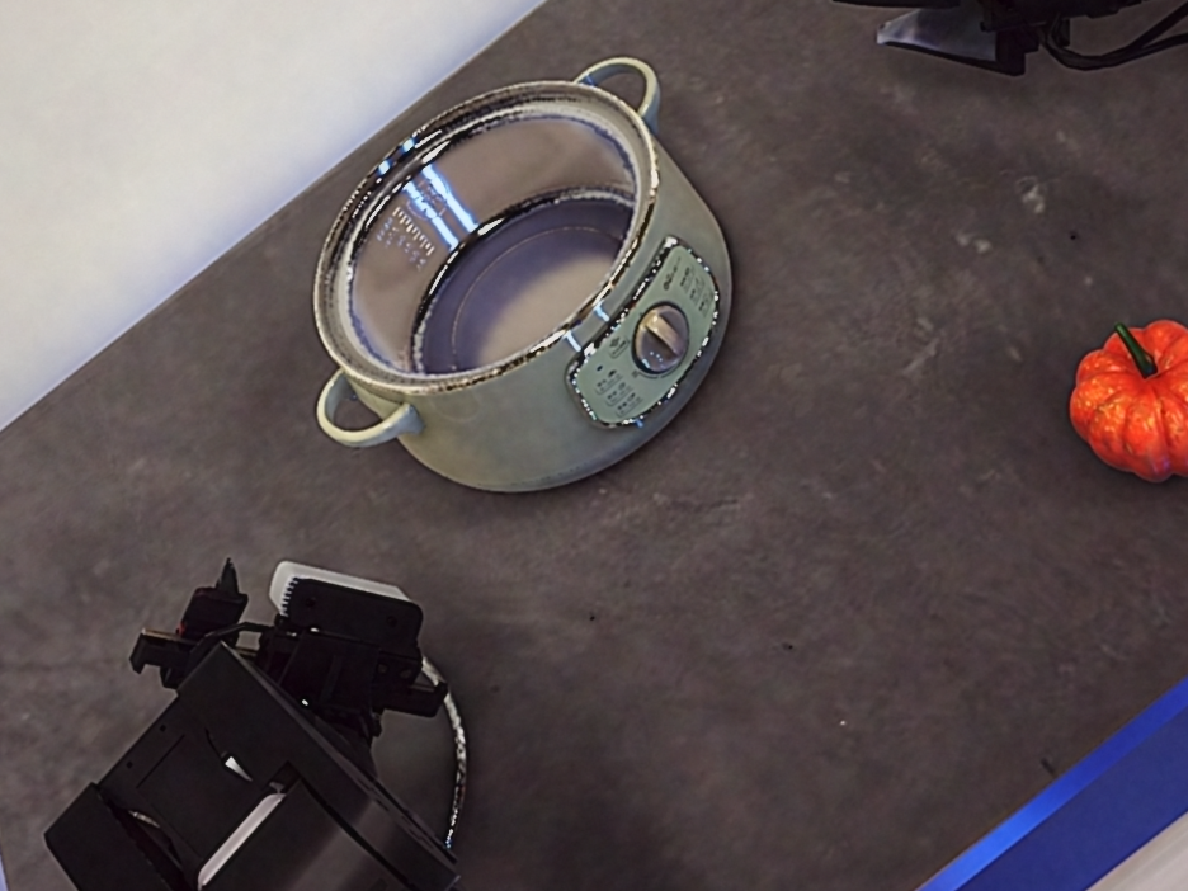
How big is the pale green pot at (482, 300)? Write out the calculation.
Physical span ≈ 24.6 cm
Opposite edges: (340, 368), (710, 210)
Span in the image = √((710 - 340)² + (368 - 210)²) = 402 px
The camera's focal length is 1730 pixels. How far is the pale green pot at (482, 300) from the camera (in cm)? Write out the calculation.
Depth = focal length × physical span / span in the image = 1730 × 24.6 / 402 = 105.9 cm
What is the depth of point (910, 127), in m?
1.126
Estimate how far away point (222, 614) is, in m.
0.902
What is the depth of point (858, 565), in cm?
95.6
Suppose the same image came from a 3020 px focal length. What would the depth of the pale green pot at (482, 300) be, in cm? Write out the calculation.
Depth = focal length × physical span / span in the image = 3020 × 24.6 / 402 = 184.8 cm
